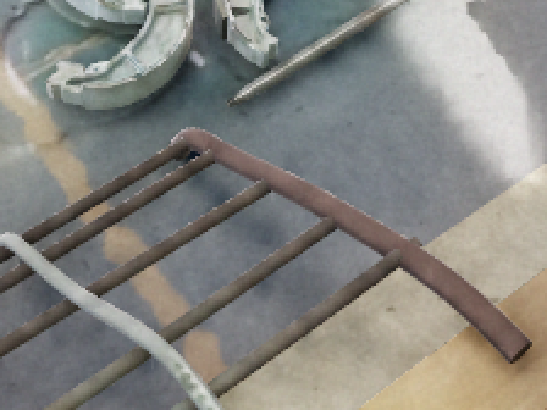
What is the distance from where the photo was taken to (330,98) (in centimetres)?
72.2

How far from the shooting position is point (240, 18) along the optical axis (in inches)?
28.77

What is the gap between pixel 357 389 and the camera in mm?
618

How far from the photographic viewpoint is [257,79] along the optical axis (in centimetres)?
71.6

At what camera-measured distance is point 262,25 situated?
722 mm

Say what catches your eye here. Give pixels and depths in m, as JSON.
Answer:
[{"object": "metal brake shoe", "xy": [164, 25], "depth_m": 0.724}]

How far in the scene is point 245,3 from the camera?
2.417 feet

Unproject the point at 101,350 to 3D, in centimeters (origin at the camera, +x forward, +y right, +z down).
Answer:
(63.1, -9.4, 8.1)

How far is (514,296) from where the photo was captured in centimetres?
48.5

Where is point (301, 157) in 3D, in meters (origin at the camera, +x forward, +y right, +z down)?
(0.699, 0.018, -0.030)

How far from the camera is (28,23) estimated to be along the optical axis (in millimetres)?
737
